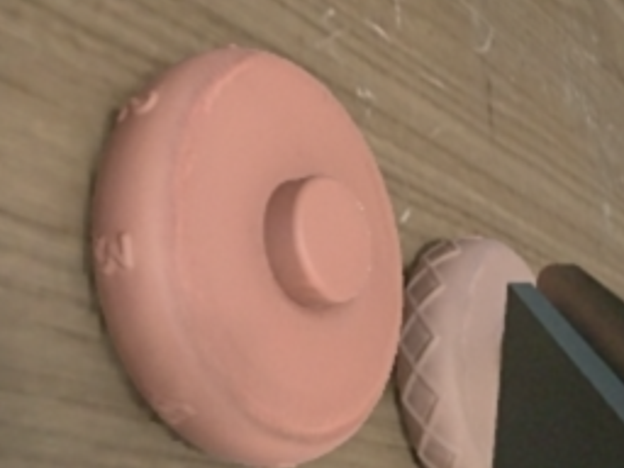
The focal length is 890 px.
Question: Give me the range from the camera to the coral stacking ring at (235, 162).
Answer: 164 mm

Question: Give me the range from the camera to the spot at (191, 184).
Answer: 154 mm

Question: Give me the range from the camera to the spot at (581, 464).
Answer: 61 mm

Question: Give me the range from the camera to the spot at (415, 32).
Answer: 271 mm

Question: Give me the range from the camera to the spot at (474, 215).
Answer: 280 mm

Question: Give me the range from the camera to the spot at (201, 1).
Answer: 192 mm

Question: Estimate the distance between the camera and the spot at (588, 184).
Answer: 368 mm

